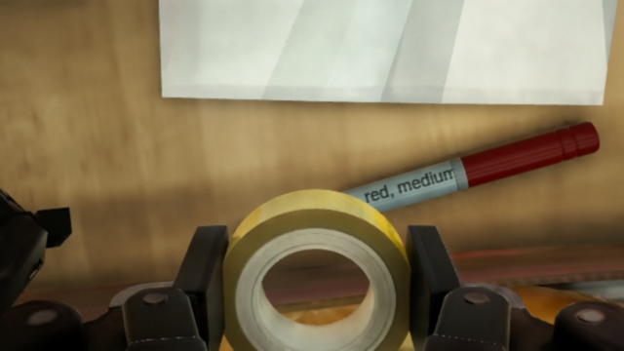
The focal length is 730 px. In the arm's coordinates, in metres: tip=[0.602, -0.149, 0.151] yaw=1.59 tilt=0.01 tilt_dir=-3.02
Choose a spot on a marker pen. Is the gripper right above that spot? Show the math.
Marker pen: pixel (395, 187)
Going straight down, the gripper lands at: (314, 151)
Offset right in the picture ≈ 0.030 m
Offset up in the picture ≈ -0.011 m
Picture right, in the arm's axes = (cos(yaw), sin(yaw)) = (cos(1.59), sin(1.59)) = (-0.019, 1.000)
Picture up, in the arm's axes = (-sin(yaw), cos(yaw)) = (-1.000, -0.019)
Move = offset right * picture right + offset up * picture up = 0.030 * (-0.019, 1.000) + (-0.011) * (-1.000, -0.019) = (0.010, 0.030) m
Goal = tip + move = (0.602, -0.149) + (0.010, 0.030) = (0.612, -0.119) m
Distance to move = sqrt(0.010^2 + 0.030^2) = 0.032 m
Lined up (within 0.02 m)? 0.032 >= 0.02, so no
